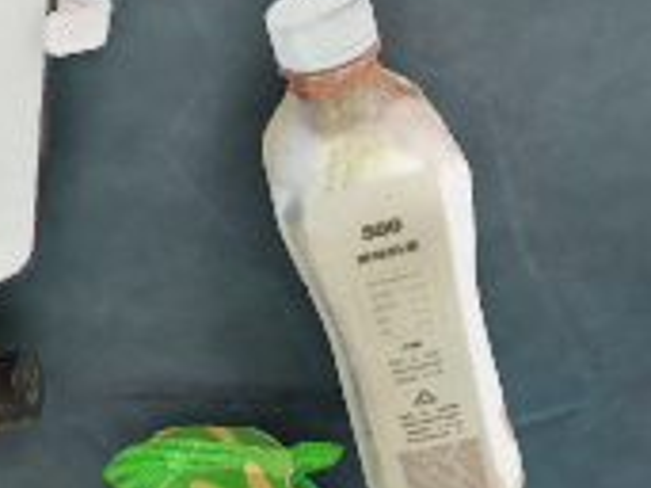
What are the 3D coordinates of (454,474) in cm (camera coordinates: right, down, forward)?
(4.3, 8.3, 29.2)

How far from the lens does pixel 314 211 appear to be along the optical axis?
0.208 meters

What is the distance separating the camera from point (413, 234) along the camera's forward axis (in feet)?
0.716

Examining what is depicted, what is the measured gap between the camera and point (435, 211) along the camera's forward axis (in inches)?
8.43

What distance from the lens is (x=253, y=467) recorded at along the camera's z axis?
0.314m

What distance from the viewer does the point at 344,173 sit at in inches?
8.08

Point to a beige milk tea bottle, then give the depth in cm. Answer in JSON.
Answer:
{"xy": [424, 428], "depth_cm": 27.6}

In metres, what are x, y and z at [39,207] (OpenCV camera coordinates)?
(-0.098, -0.012, 0.225)

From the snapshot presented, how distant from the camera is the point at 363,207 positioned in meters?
0.209

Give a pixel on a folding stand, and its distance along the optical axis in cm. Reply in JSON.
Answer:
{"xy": [78, 32], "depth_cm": 18.6}

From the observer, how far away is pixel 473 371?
26.4 centimetres

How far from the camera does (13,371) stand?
0.254 metres
